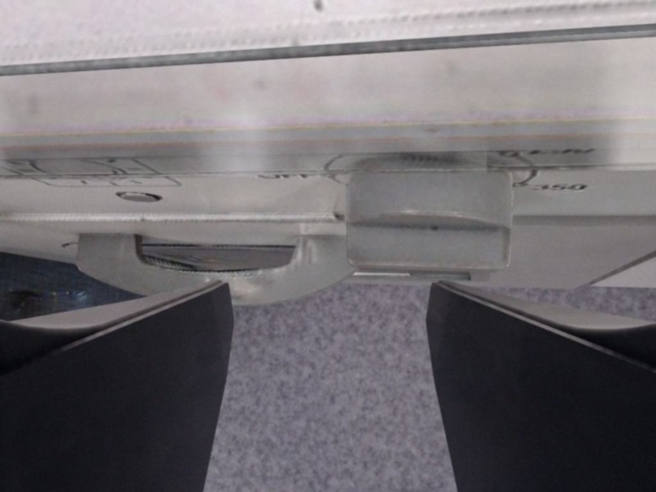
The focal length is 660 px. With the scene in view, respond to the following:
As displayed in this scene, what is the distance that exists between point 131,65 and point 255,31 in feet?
0.123

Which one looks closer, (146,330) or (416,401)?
(146,330)

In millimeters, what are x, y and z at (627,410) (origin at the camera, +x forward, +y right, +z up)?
(48, 22, -12)

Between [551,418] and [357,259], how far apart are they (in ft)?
0.312

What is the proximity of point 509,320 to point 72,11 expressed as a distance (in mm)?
94

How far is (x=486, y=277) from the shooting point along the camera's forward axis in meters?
0.404

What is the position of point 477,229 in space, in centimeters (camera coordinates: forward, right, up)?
(15.6, 3.6, 0.4)

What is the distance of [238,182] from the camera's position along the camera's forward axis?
0.183 meters

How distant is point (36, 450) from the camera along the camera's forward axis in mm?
48

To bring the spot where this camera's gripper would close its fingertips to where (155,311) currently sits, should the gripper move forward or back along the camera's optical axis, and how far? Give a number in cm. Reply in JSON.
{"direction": "back", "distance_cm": 4.9}

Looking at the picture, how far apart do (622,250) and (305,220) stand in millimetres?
132

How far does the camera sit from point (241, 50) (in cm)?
7.3

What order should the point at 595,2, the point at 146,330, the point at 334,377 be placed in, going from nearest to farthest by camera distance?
the point at 146,330 < the point at 595,2 < the point at 334,377

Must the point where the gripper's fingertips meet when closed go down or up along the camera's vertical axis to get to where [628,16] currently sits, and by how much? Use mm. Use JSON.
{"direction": "up", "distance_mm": 44}

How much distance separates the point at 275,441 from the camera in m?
0.750

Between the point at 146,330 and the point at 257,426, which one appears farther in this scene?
the point at 257,426

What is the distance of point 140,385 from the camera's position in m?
0.071

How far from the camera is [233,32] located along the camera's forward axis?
0.110 metres

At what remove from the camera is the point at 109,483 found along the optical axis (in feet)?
0.208

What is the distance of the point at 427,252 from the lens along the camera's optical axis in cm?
15.6

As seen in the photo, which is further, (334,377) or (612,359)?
(334,377)

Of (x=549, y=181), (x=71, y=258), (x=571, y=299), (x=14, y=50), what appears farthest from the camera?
(x=571, y=299)

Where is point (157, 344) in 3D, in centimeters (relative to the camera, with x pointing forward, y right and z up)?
(7.7, -2.0, -1.2)

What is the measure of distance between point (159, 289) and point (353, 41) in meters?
0.187

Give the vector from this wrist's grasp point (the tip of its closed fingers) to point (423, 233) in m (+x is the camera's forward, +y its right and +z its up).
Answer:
(0.030, 0.022, 0.013)

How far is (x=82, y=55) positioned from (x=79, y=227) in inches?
6.26

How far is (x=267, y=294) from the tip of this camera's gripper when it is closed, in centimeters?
13.4
